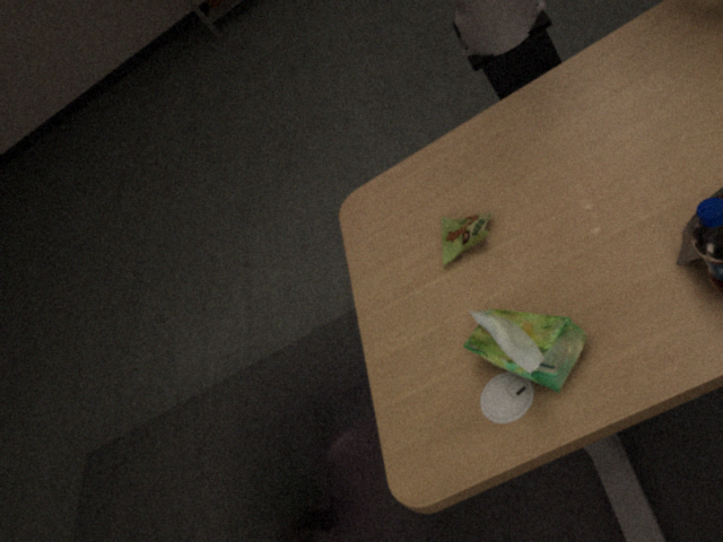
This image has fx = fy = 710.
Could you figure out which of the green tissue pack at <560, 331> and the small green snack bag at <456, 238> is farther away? the small green snack bag
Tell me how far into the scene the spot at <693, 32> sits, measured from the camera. 116.0 centimeters
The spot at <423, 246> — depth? 122.1 centimeters
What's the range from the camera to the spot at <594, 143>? 113.7 centimeters
